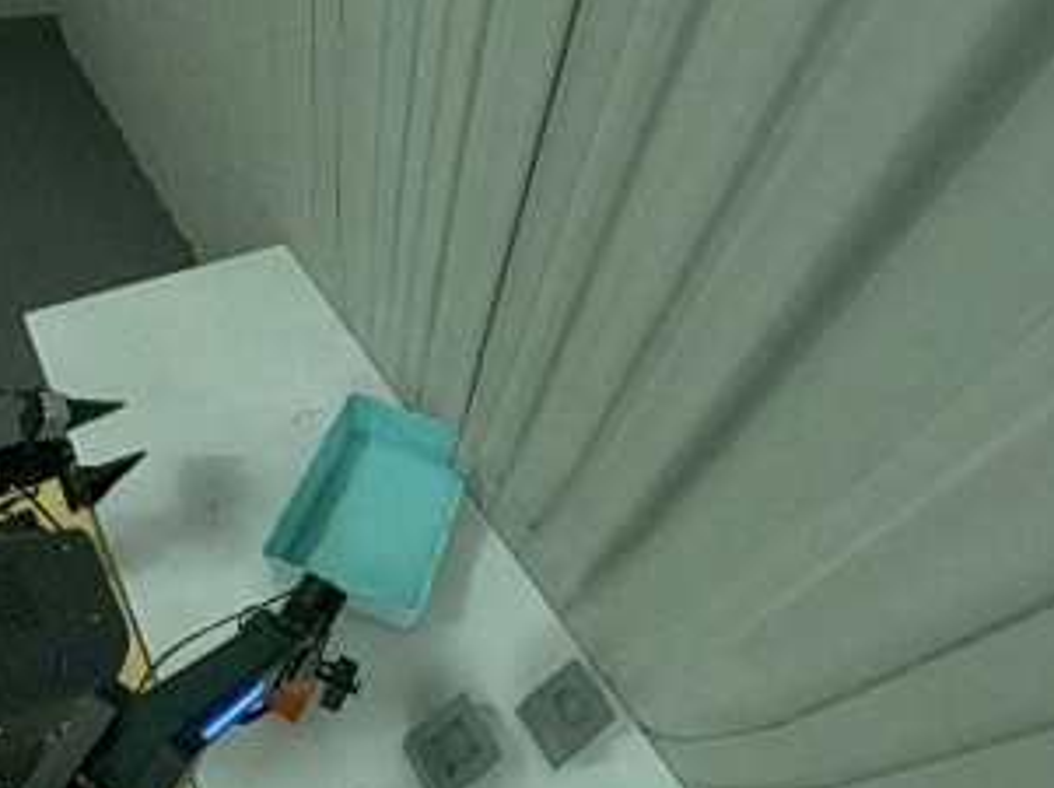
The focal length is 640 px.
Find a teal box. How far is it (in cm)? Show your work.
Location: (344, 506)
Opposite edges: (300, 480), (448, 534)
Span in pixels = sqrt((448 - 300)**2 + (534 - 480)**2) = 158 px
True span ~ 26.5 cm
Distance = focal length * true span / span in pixels = 640 * 26.5 / 158 = 107.3 cm
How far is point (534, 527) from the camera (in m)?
1.00
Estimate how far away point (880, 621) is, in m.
0.55
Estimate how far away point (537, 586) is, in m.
1.05
